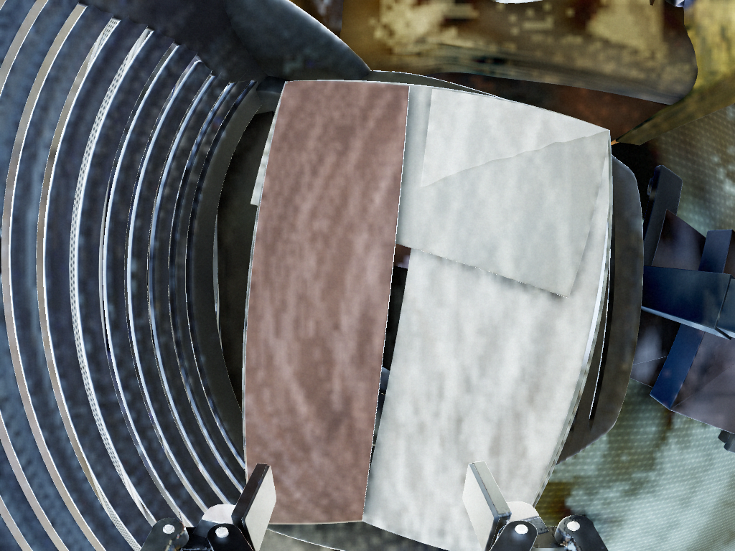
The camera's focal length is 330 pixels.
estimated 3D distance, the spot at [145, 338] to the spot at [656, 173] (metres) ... 0.967
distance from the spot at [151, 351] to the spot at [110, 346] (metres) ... 0.041
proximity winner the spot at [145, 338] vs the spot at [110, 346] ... spot at [110, 346]
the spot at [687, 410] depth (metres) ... 0.456
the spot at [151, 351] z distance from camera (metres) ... 0.231
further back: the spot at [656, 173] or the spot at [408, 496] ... spot at [656, 173]
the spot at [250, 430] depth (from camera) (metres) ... 0.207
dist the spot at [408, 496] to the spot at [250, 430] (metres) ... 0.123
